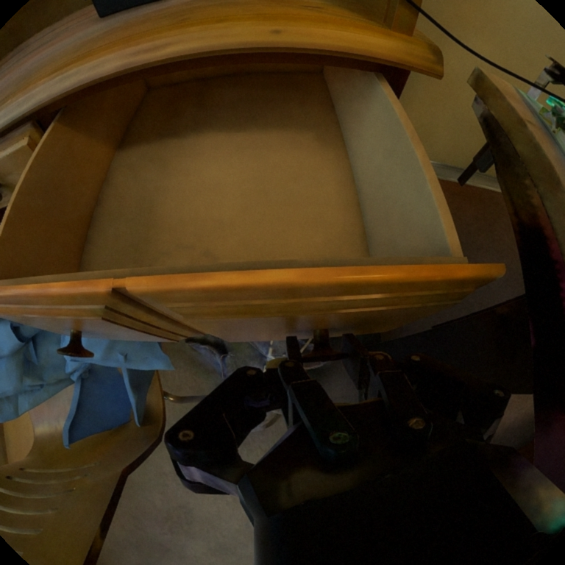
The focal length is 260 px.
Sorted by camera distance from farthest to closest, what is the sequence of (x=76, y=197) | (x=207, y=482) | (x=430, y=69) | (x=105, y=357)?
(x=105, y=357) → (x=76, y=197) → (x=430, y=69) → (x=207, y=482)

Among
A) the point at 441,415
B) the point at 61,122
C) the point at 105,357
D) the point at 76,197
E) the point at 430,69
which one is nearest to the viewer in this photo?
the point at 441,415

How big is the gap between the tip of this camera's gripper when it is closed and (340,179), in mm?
188

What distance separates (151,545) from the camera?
1.772 feet

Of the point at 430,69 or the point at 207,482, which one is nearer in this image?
the point at 207,482

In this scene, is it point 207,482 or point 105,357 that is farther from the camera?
point 105,357

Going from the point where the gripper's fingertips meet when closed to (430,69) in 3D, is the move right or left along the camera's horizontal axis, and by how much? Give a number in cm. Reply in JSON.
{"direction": "right", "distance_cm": 9.3}

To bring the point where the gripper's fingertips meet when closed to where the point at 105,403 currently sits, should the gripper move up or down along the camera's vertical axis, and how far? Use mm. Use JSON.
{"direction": "down", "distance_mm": 156}

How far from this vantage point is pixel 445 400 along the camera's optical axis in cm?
9.9

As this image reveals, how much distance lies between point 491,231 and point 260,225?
4.377 feet

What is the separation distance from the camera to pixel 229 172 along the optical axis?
26.6 centimetres

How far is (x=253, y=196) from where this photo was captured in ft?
0.839

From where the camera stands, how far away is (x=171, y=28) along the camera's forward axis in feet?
0.372

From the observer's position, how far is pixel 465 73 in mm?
521

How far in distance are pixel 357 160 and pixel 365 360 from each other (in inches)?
8.30

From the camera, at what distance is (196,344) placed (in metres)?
0.729

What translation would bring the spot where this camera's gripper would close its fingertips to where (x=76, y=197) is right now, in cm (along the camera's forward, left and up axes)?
(4.9, 25.3, 13.8)

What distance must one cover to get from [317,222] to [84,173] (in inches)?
10.77

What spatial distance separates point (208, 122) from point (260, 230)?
0.189m

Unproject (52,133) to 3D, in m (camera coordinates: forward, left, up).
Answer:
(0.157, 0.229, 0.148)

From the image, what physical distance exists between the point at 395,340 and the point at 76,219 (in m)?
0.563

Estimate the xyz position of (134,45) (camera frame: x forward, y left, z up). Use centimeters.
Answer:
(11.3, 10.9, 17.5)

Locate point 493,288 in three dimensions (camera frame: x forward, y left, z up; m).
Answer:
(0.911, -0.950, -0.028)

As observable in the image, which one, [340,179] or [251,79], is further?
[251,79]

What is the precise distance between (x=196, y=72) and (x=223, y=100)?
0.345 ft

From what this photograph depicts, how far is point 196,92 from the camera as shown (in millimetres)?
320

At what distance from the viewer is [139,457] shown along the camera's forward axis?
21.9cm
